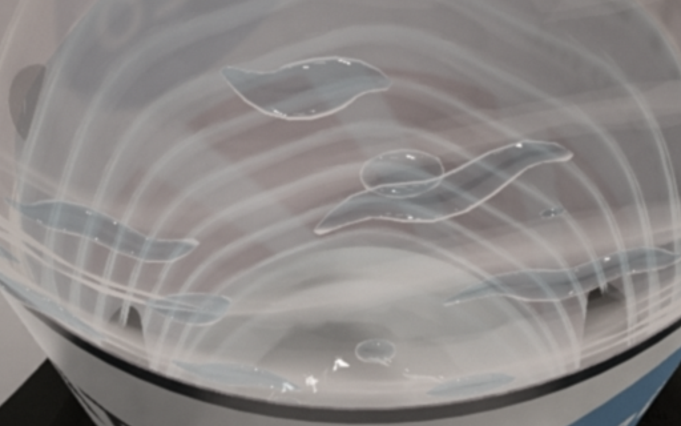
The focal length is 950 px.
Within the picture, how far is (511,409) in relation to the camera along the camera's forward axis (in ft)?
0.173

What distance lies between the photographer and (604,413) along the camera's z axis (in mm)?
62

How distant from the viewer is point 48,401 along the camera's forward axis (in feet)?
0.323

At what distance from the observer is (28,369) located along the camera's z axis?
0.802 feet

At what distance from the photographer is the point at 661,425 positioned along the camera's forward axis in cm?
9.5

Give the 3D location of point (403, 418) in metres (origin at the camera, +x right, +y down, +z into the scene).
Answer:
(0.003, 0.011, 0.051)

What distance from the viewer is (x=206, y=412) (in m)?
0.054

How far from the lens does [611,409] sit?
0.203ft

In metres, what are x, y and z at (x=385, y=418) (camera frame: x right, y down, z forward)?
(0.002, 0.011, 0.051)

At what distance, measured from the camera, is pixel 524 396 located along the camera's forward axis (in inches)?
2.02

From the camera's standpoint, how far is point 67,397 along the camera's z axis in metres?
0.099

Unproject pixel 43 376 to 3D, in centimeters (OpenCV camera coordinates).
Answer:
(-3.3, 1.8, 10.3)

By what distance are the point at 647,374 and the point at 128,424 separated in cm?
3.5
